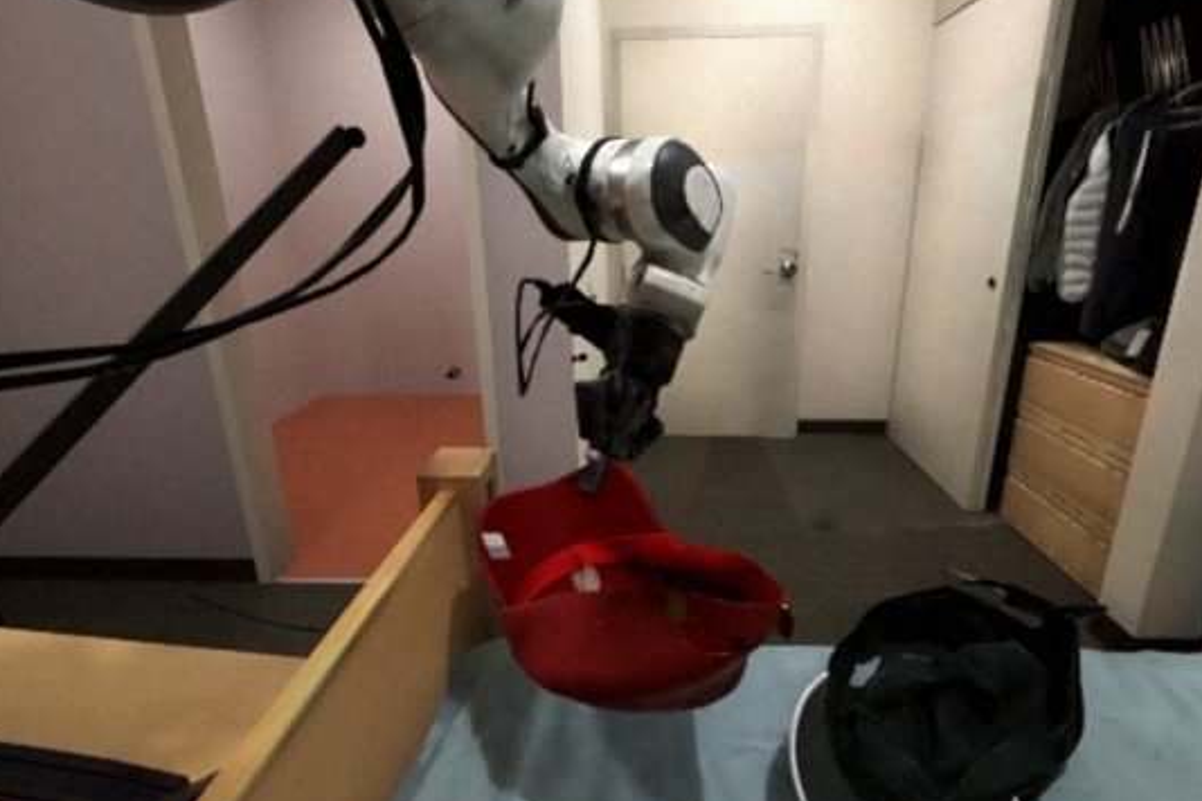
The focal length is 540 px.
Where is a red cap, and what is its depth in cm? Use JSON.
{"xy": [557, 561], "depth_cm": 49.0}
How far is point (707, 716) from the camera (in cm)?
47.6
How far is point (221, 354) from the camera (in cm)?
169.3
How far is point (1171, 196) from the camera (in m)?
1.561
